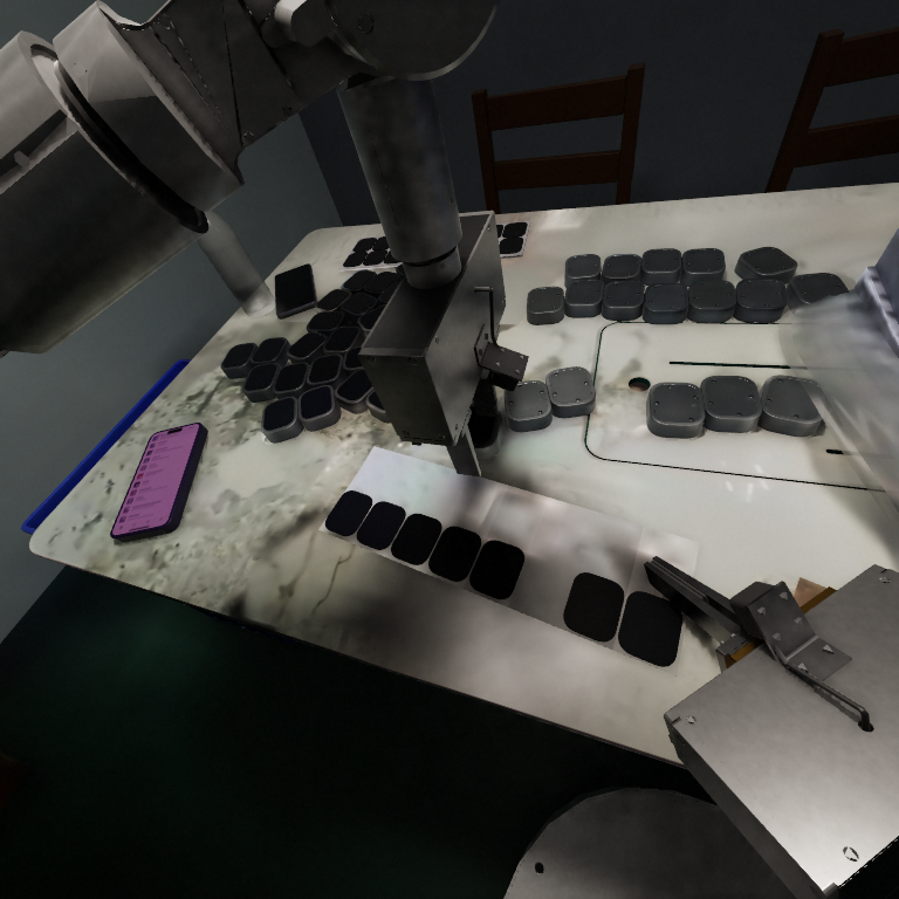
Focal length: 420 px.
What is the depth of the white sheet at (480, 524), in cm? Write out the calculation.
Physical span ≈ 32.6 cm
Endpoints: (357, 474), (660, 598)
Span in the image = √((660 - 357)² + (598 - 474)²) = 327 px
Distance from the camera = focal length × physical span / span in the image = 420 × 32.6 / 327 = 41.9 cm
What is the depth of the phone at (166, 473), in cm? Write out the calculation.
Physical span ≈ 16.4 cm
Endpoints: (140, 539), (187, 425)
Span in the image = √((187 - 140)² + (539 - 425)²) = 123 px
Distance from the camera = focal length × physical span / span in the image = 420 × 16.4 / 123 = 56.0 cm
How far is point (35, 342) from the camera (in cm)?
17.7
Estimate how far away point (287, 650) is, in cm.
114.1
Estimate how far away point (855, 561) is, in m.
0.332
